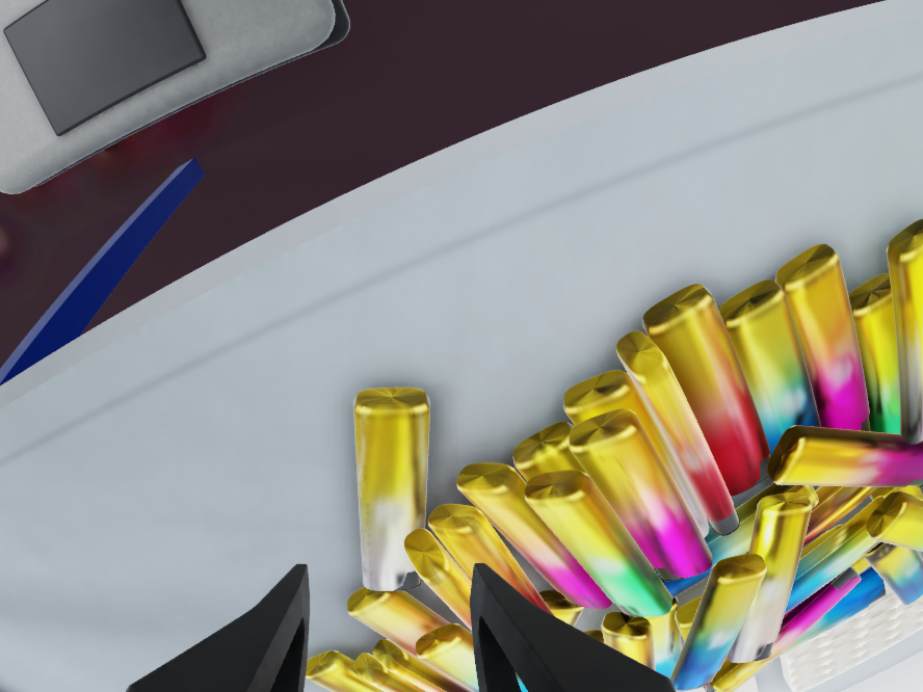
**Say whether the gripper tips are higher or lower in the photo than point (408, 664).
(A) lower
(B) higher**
B

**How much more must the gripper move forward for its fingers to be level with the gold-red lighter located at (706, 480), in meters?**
0.017 meters

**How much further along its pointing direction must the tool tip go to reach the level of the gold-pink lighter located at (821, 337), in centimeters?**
1.7 centimeters

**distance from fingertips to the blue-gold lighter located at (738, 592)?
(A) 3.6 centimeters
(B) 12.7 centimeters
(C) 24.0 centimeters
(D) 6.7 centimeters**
B

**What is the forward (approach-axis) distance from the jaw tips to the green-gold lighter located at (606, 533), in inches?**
0.6 inches

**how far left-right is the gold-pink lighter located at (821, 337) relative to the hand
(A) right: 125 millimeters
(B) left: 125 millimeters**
A

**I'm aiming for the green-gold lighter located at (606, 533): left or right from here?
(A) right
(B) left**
A

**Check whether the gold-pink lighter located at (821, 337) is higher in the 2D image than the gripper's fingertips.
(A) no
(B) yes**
B

